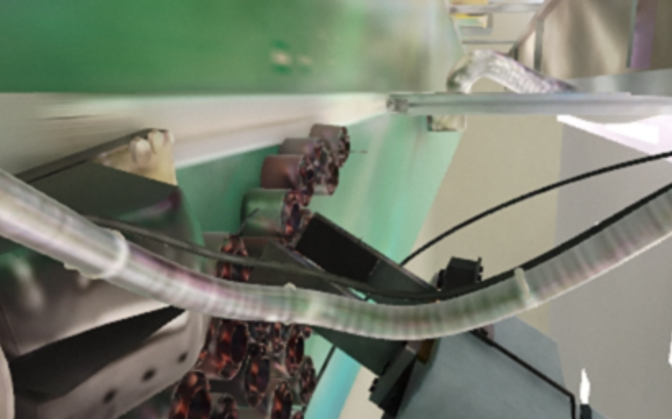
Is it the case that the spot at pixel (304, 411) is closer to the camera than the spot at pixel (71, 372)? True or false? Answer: False.
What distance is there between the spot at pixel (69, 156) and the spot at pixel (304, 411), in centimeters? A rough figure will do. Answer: 41
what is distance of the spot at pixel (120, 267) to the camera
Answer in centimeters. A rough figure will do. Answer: 15
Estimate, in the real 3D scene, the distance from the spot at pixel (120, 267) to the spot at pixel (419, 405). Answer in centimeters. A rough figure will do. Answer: 16
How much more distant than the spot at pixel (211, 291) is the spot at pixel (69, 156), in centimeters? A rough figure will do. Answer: 9
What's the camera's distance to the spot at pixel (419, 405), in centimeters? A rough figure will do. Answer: 25
